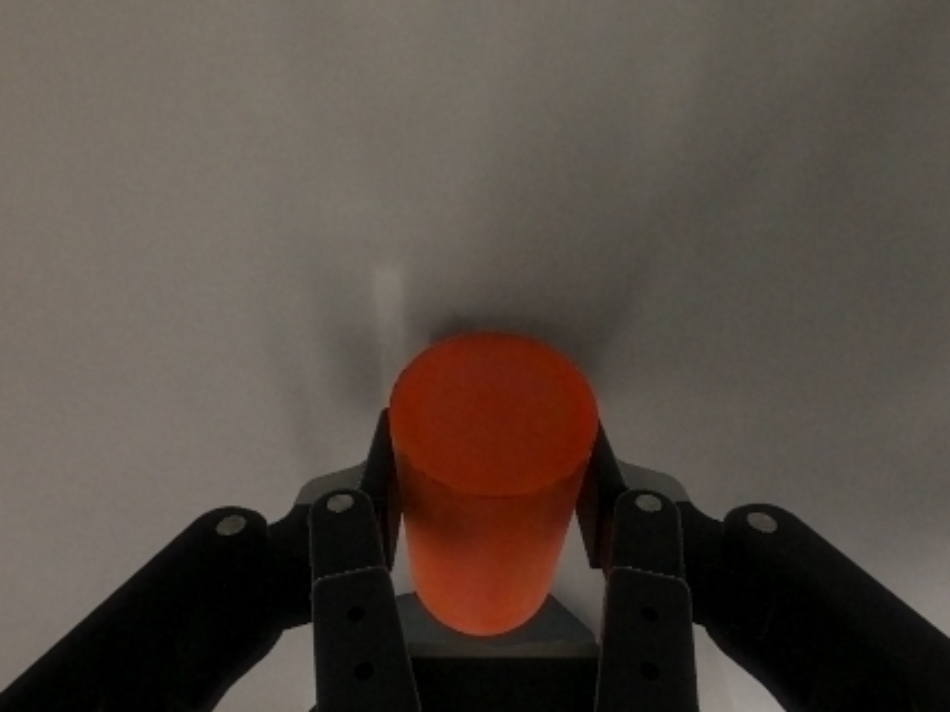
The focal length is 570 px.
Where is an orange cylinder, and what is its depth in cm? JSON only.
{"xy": [453, 435], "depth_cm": 11.7}
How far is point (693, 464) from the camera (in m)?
0.194
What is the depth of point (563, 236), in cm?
13.2
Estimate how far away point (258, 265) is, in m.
0.140
